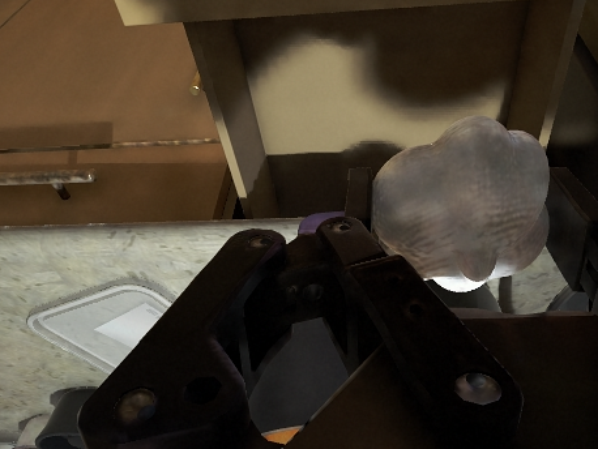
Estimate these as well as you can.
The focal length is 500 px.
Depth-wise, the surface at (235, 178) or the surface at (157, 65): which comes first?
Answer:
The surface at (235, 178).
I'd like the distance from the camera to the surface at (485, 11). Answer in meters. No need to be exact.
Answer:
~0.37m.
is the surface at (173, 30) behind the surface at (171, 355) depth-wise
Answer:
Yes.
Would you say the surface at (105, 56) lies more than 0.46m from where the camera is?
Answer:
Yes.
I'd like the distance from the camera to the surface at (575, 326). Answer in meters. No need to be exact.
Answer:
~0.09m.
Taking depth into account, what's the distance between the surface at (157, 65) and the surface at (485, 11), in meters? No need to be exact.
Answer:
~0.42m.
